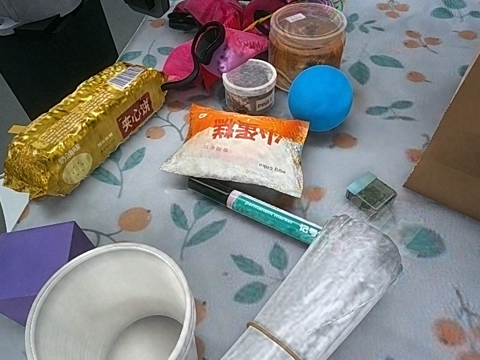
Input: What's the grasp width for the blue ball seen at 330,97 in m? Tell me briefly.
Output: Roughly 0.061 m.
Input: Seen from the camera, which is farther off, the gold snack pack seen at 55,162 or the white paper cup seen at 122,351? Tell me briefly.
Output: The gold snack pack lies farther out.
Input: The length of the gold snack pack seen at 55,162 is what in m? Tell me briefly.
Output: Roughly 0.172 m.
